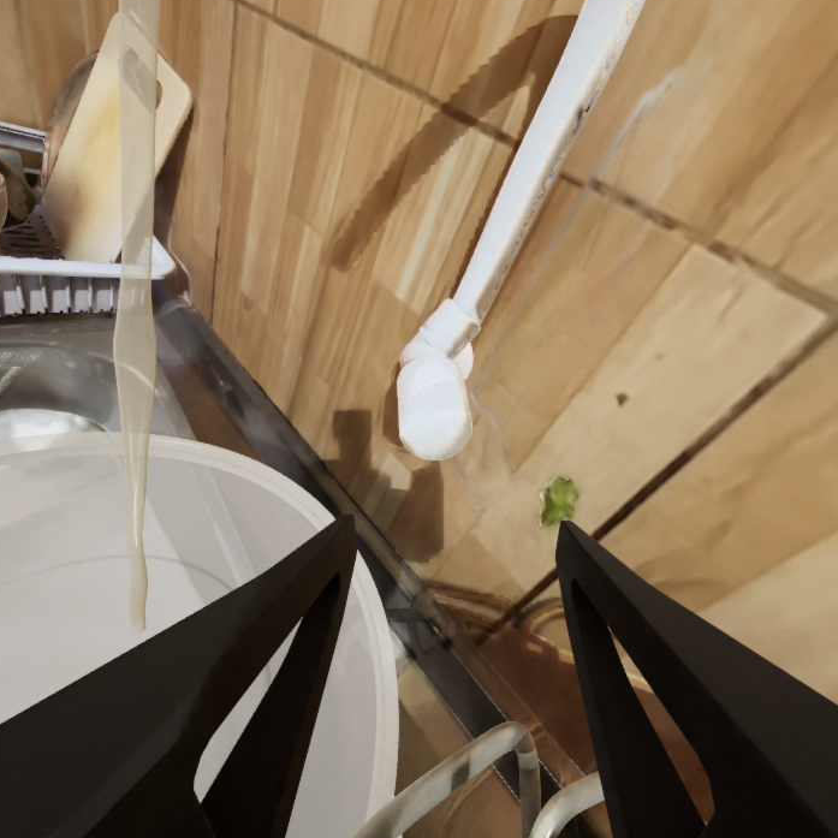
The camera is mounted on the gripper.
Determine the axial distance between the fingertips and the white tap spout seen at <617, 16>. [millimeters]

97

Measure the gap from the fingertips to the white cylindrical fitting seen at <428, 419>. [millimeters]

68

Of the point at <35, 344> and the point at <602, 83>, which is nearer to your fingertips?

point at <602, 83>

